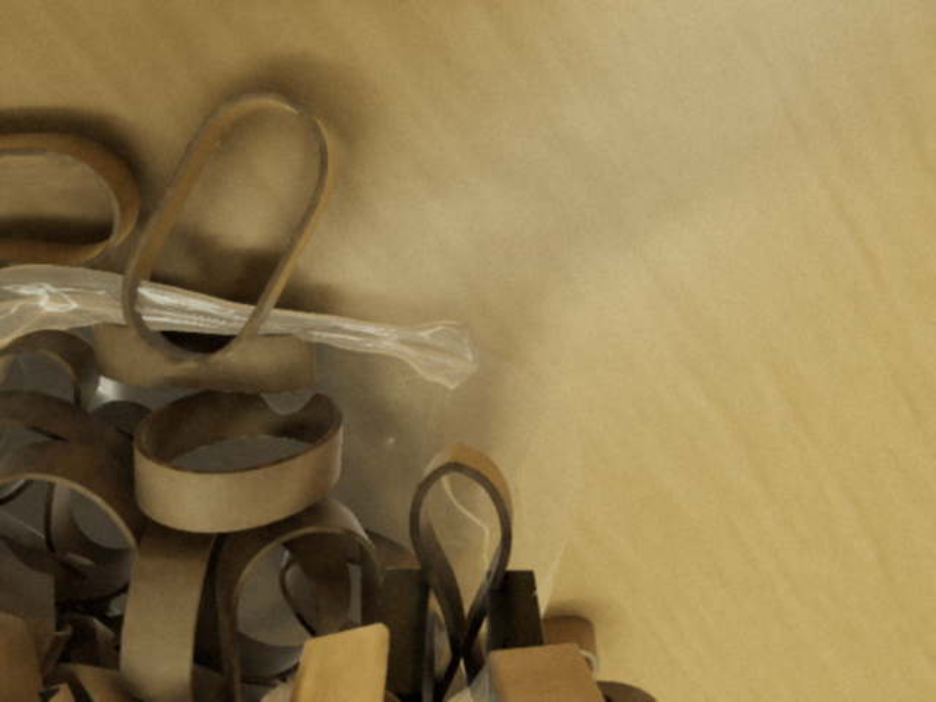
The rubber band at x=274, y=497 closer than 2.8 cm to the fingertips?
no
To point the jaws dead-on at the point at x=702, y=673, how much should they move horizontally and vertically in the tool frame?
right: 5.5 cm, down: 5.3 cm
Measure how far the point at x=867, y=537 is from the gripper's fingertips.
11.9 cm
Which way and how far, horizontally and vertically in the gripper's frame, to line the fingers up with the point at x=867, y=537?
right: 8.8 cm, down: 1.7 cm
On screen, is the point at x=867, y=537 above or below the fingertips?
above
